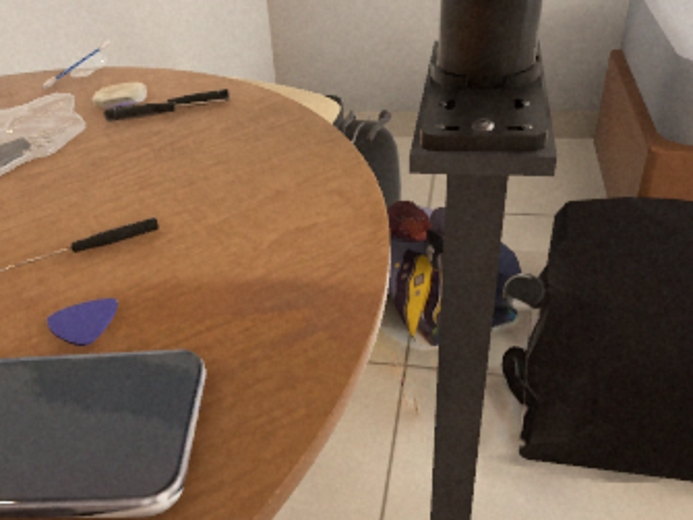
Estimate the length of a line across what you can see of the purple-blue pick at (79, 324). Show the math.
True size ≈ 2.7 cm
Edge pixels: (52, 332), (113, 316)
Apparent size = sqrt((113 - 52)^2 + (332 - 316)^2) = 63 px
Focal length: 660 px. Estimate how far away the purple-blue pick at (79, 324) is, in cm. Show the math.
Depth = focal length * true size / apparent size = 660 * 2.7 / 63 = 28.3 cm
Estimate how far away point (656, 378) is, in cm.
101.5
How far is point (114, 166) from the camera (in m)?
0.429
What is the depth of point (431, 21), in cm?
196.7
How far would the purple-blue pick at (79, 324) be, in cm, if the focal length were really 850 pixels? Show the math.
Depth = focal length * true size / apparent size = 850 * 2.7 / 63 = 36.4 cm
